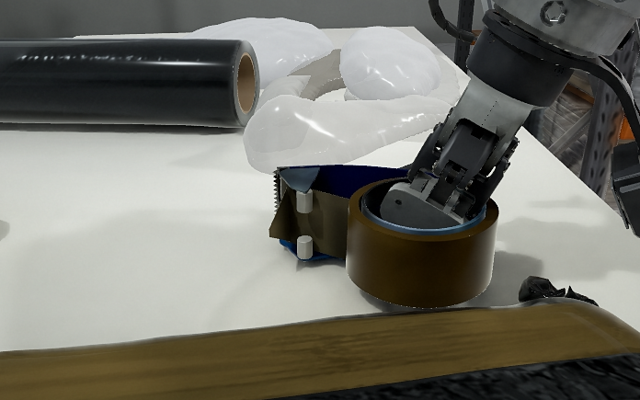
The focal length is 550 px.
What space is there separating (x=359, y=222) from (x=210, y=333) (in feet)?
0.377

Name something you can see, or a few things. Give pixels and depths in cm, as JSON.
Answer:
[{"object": "brown tape roll", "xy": [401, 252], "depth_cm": 31.4}, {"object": "crumpled plastic wrap", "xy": [395, 97], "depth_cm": 68.7}, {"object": "black stretch film roll", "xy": [154, 85], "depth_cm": 63.2}]

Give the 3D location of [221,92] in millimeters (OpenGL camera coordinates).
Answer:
(-113, 123, -624)

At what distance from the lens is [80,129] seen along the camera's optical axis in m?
0.695

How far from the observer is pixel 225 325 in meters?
0.338

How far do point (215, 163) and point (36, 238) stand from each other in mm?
196

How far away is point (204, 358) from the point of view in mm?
239

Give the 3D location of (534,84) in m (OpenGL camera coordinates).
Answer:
(0.117, 0.063, -0.302)

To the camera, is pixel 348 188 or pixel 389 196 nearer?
pixel 389 196

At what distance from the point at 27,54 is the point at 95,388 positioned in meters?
0.566

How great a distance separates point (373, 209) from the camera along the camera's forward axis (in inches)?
14.86

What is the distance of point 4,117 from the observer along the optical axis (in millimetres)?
690

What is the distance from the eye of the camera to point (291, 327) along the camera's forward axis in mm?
257

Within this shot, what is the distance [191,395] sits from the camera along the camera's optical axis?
0.725 feet

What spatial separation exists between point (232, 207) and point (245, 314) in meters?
0.156

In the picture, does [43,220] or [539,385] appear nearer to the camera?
[539,385]

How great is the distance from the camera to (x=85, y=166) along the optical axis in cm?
57.8

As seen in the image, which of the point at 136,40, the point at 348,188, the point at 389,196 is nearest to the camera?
the point at 389,196
